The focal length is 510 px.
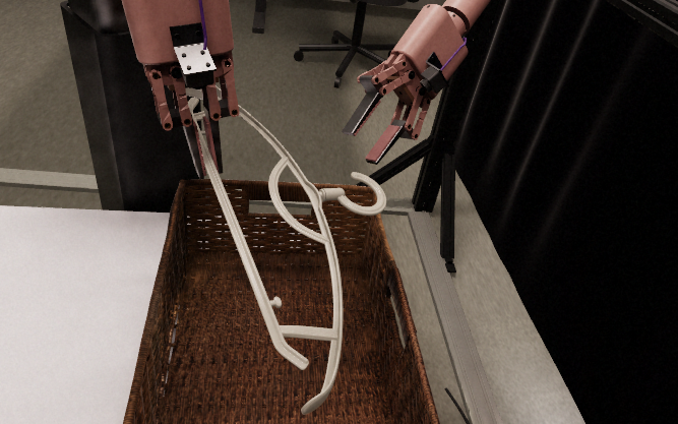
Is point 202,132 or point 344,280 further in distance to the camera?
point 344,280

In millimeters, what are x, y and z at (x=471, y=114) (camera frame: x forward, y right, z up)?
(2043, 523, 386)

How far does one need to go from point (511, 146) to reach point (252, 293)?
4.288 ft

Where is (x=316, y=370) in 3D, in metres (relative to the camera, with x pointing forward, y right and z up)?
(0.589, -0.026, -0.183)

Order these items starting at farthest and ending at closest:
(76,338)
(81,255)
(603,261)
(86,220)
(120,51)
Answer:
(603,261) > (86,220) > (81,255) > (120,51) > (76,338)

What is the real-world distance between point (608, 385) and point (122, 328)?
1.164m

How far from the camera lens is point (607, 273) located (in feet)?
4.202

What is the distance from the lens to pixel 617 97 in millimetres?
1240

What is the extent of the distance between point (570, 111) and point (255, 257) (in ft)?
3.530

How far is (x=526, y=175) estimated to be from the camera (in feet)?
5.271

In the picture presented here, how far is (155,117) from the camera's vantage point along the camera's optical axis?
2.408 ft

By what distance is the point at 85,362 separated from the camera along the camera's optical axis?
0.569 m

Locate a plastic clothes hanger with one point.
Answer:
[273,326]

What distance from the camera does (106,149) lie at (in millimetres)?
762

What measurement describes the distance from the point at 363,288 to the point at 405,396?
20.1 centimetres

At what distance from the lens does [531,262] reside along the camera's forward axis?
159.9cm

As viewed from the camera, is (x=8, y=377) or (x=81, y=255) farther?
(x=81, y=255)

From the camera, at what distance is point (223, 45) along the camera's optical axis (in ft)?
1.509
